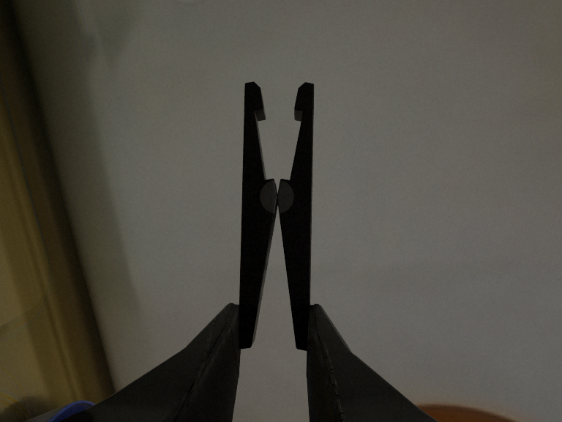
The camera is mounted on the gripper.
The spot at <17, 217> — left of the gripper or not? Yes
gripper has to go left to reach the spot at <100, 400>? Yes
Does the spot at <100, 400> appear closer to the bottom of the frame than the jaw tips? Yes
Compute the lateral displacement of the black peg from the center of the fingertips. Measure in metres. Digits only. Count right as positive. -0.003
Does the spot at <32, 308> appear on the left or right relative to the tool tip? left
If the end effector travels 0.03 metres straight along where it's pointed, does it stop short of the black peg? No
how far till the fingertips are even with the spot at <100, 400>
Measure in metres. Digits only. 0.073
